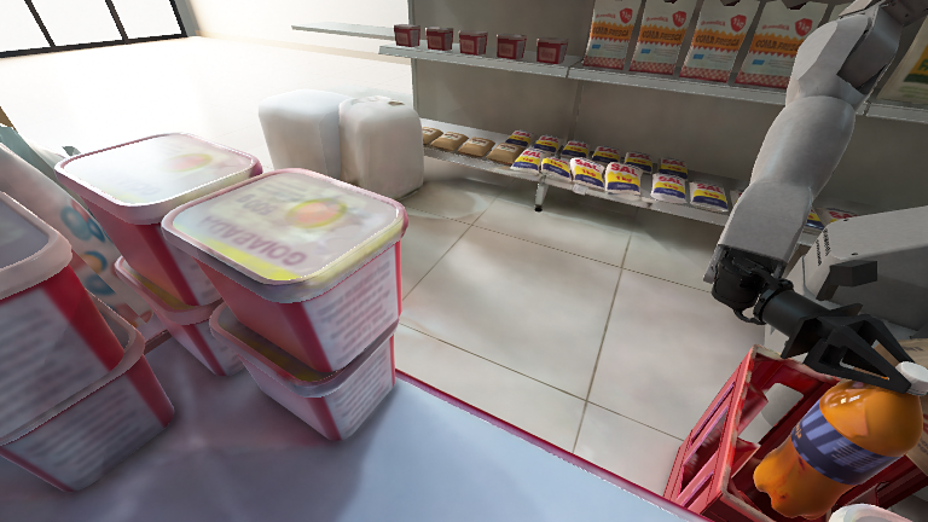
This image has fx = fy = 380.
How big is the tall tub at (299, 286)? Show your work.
Real size ≈ 12.5 cm
Edges: (246, 180), (382, 332)
Size in pixels = √((382 − 246)² + (332 − 180)²) = 204 px
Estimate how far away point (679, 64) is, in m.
1.510
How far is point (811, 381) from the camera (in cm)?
61.4
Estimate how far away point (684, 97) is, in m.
1.560
